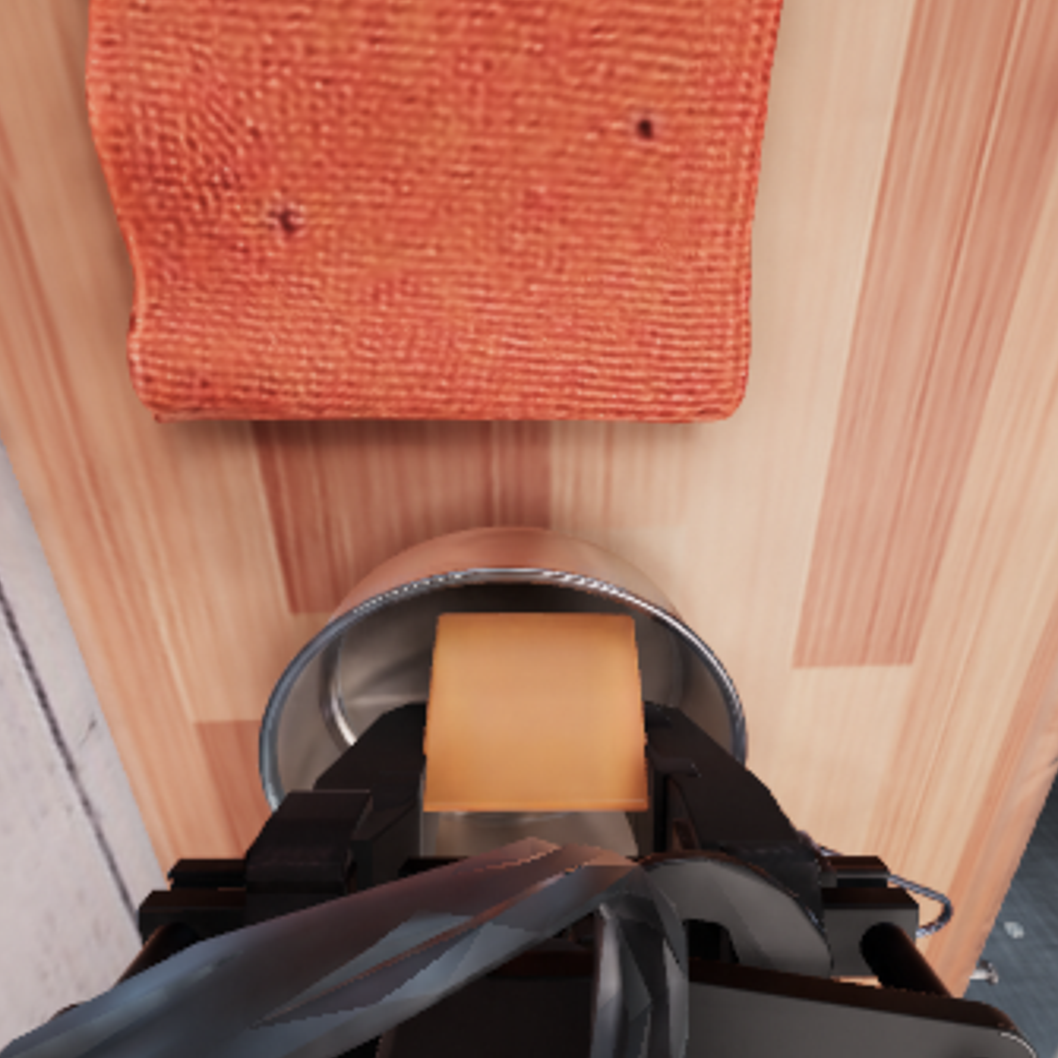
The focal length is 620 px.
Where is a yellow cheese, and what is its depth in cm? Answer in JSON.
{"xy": [516, 721], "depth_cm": 10.8}
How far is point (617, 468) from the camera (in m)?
0.133
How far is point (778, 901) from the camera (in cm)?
7.1
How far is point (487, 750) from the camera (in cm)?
10.5
